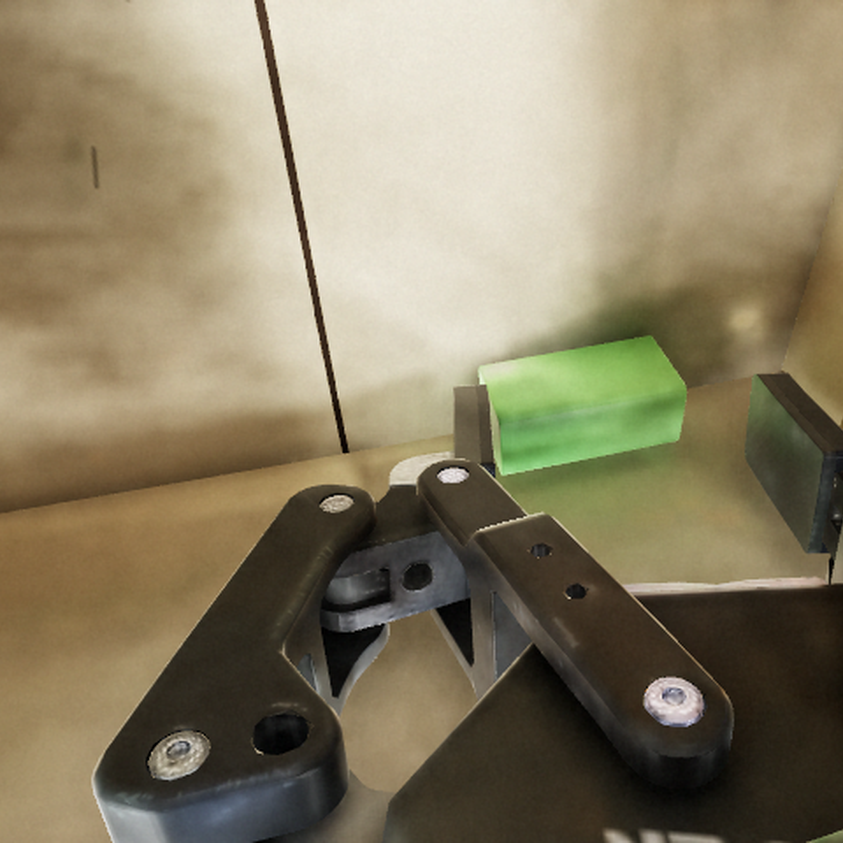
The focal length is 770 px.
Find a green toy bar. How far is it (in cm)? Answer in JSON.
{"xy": [559, 404], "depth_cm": 16.7}
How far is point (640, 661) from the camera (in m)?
0.079
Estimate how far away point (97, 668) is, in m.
0.145
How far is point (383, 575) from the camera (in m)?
0.122
